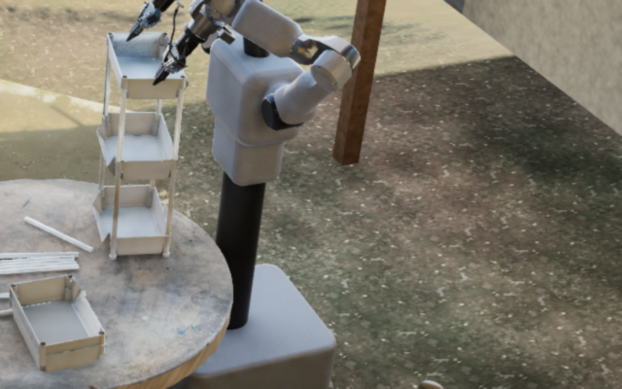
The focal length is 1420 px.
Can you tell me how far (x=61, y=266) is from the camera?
392.9 centimetres

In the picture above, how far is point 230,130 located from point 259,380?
0.813 m

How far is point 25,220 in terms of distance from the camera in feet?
13.477

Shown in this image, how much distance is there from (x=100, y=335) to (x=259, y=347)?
0.859 metres

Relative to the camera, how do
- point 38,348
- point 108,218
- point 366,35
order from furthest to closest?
point 366,35 > point 108,218 > point 38,348

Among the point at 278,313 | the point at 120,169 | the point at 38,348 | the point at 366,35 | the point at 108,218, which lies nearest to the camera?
the point at 38,348

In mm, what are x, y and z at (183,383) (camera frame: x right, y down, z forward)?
(-379, 561, 4215)

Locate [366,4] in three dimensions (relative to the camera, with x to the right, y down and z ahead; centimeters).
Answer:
(21.5, -73.0, 546.1)

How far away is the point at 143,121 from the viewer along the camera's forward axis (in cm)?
410.0

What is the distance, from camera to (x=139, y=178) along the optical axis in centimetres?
389.5

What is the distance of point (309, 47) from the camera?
11.530 ft

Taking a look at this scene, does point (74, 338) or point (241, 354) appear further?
point (241, 354)

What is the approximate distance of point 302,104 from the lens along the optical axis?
366.3cm

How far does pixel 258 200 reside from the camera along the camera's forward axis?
13.623ft

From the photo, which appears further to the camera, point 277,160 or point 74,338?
point 277,160

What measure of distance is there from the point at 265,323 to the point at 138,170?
0.794 m

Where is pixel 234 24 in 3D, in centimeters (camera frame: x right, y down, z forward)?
(-19.3, -42.8, 358.7)

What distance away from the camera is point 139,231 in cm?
413.4

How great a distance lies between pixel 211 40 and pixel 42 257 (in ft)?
2.559

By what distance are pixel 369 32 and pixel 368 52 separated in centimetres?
8.6

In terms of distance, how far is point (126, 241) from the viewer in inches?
157.21

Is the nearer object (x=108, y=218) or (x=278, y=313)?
(x=108, y=218)

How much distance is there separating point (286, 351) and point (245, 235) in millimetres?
395
